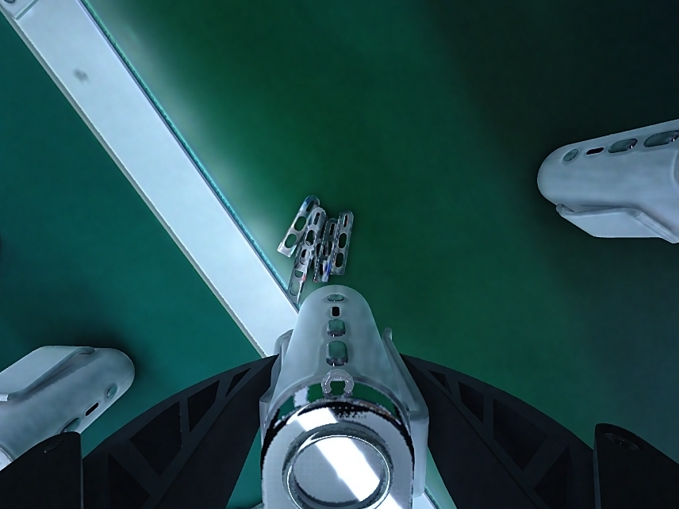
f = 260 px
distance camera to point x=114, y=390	0.176 meters
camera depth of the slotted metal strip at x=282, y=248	0.175 meters
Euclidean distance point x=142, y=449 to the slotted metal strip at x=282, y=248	0.123 meters
